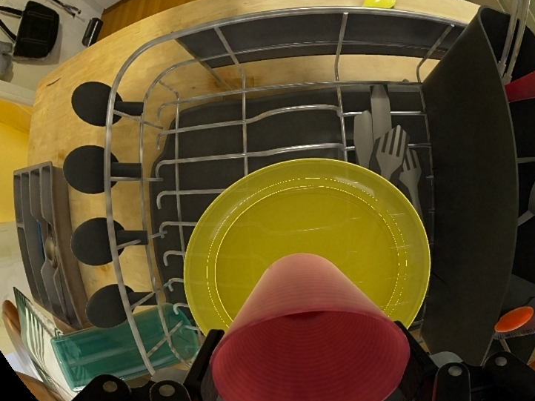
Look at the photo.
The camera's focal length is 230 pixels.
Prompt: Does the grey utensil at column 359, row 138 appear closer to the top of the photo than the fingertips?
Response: Yes.

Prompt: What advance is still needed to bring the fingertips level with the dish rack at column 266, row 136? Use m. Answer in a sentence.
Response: The fingertips would come level with the dish rack at column 266, row 136 after a forward move of 0.142 m.

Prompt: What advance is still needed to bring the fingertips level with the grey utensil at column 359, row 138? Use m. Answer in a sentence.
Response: The fingertips would come level with the grey utensil at column 359, row 138 after a forward move of 0.096 m.

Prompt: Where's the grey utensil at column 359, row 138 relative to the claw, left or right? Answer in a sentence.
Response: To grasp the grey utensil at column 359, row 138, the jaws have to slide right.

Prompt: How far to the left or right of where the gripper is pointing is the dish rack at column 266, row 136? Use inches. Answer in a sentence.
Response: Compared with the fingertips, the dish rack at column 266, row 136 sits off to the side by 1.1 in left.

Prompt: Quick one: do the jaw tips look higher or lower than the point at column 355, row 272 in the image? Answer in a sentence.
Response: The jaw tips are lower in the image.

